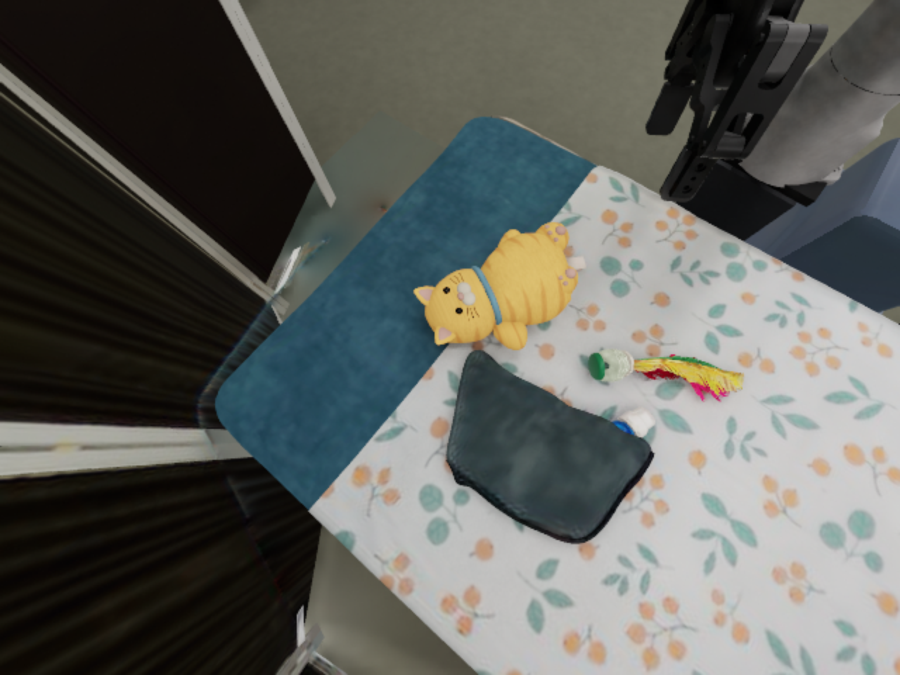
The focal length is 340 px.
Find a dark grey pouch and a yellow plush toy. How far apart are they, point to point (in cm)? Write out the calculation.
Dark grey pouch: pixel (491, 452), depth ≈ 43.2 cm
Yellow plush toy: pixel (468, 297), depth ≈ 41.2 cm
Gap across the image ≈ 19.9 cm
Depth gap = 43.2 - 41.2 = 2.0 cm
Straight-line distance = √(gap across the image² + depth gap²) = √(19.9² + 2.0²) = 20.0 cm
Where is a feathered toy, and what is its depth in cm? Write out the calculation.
Pixel: (609, 363)
Edge pixels: (589, 357), (742, 388)
Size in the image = √((742 - 589)² + (388 - 357)²) = 156 px
Real size ≈ 19.8 cm
Depth = focal length · real size / size in the image = 340 · 19.8 / 156 = 43.2 cm
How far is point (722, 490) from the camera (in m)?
0.422
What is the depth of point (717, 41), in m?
0.194
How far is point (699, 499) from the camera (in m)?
0.420
